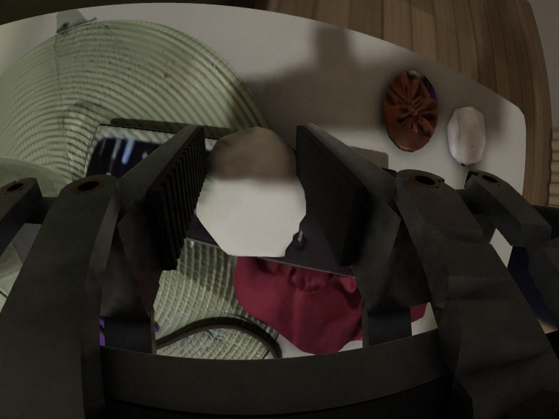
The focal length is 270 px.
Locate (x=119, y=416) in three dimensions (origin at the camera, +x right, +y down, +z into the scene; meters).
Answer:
(-0.011, 0.015, 0.013)

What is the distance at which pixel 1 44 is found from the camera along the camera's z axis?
13.0 centimetres

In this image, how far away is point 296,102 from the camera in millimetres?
180

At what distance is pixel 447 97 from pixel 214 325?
275 millimetres

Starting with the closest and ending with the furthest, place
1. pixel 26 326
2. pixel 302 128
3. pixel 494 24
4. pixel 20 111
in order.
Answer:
pixel 26 326 < pixel 302 128 < pixel 20 111 < pixel 494 24

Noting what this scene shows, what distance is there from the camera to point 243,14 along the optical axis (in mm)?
166

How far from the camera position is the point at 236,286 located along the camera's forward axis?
0.178 m

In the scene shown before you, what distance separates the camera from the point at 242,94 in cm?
17.4

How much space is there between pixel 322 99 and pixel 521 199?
0.167 metres

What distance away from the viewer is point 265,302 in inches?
7.01

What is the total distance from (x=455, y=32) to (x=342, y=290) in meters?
1.497

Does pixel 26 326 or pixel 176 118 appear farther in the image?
pixel 176 118

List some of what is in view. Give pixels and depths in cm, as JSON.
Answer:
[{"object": "white fabric circle", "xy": [248, 174], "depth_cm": 10.8}, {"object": "brown gathered fabric flower", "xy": [402, 121], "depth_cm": 18.2}, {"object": "dark brown cable", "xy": [254, 332], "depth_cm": 19.0}]

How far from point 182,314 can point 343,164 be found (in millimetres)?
180

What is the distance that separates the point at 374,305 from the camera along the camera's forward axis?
49mm

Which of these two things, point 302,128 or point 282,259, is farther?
point 282,259

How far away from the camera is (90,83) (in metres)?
0.156

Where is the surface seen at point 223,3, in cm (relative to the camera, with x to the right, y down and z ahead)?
(-9.6, -39.2, 39.2)
